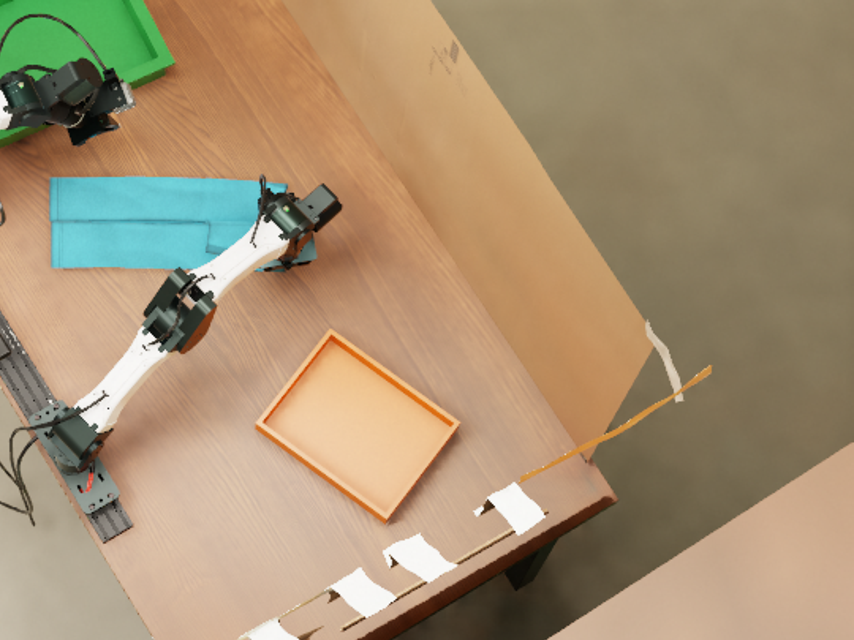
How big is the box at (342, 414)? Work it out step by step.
Real span ≈ 28.4 cm
Edge pixels: (292, 377), (423, 474)
Apparent span = √((423 − 292)² + (474 − 377)²) = 163 px
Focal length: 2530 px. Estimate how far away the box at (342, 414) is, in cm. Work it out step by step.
Distance = focal length × real span ÷ apparent span = 2530 × 28.4 ÷ 163 = 440.8 cm
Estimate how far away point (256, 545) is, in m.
4.332
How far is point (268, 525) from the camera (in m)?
4.343
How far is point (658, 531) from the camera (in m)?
5.138
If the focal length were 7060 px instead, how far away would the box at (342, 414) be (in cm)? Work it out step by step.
Distance = focal length × real span ÷ apparent span = 7060 × 28.4 ÷ 163 = 1230.1 cm
